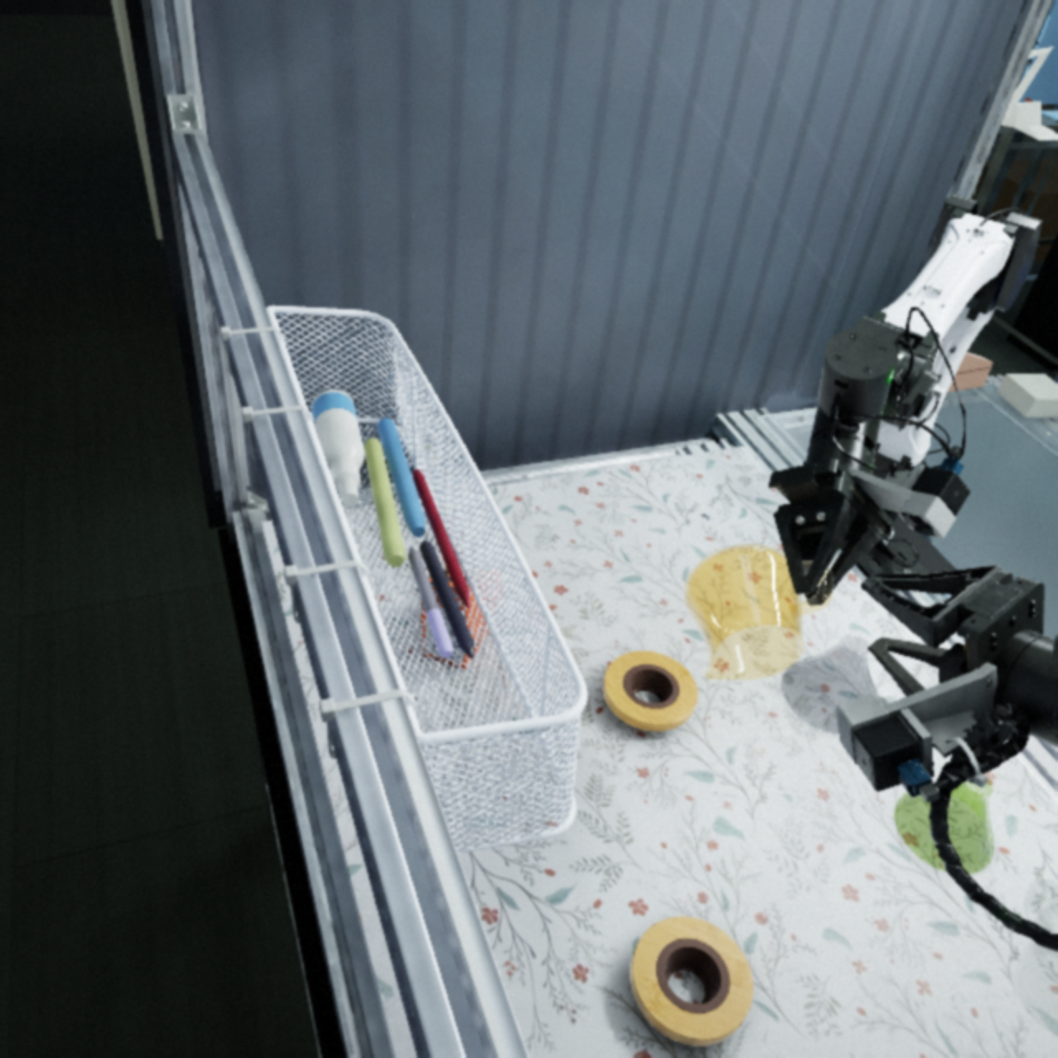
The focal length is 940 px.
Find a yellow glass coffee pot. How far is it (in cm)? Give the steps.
Position in the image: (748, 595)
Opposite edges: (757, 544), (757, 679)
Span in the image = 679 - 544 = 135 px
Real span ≈ 11.7 cm
Depth = focal length · real span / span in the image = 940 · 11.7 / 135 = 81.5 cm
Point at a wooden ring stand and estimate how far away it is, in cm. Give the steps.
Position in the image: (705, 946)
Opposite edges: (649, 1023), (732, 940)
Span in the image = √((732 - 649)² + (1023 - 940)²) = 117 px
Real span ≈ 9.9 cm
Depth = focal length · real span / span in the image = 940 · 9.9 / 117 = 79.5 cm
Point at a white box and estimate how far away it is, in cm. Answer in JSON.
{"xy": [1034, 389], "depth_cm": 154.2}
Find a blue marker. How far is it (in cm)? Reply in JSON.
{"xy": [386, 432], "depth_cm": 71.0}
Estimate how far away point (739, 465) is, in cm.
136.0
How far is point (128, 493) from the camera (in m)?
2.33
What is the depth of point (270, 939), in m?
1.54
